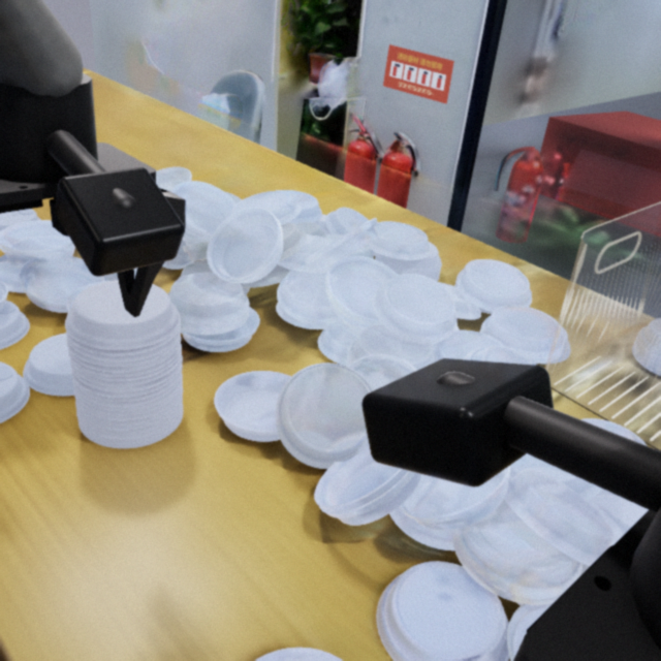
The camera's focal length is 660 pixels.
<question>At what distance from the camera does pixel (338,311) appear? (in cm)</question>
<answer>about 63.1 cm</answer>
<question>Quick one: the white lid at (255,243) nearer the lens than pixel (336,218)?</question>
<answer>yes</answer>
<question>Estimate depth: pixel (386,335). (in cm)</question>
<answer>about 61.3 cm</answer>
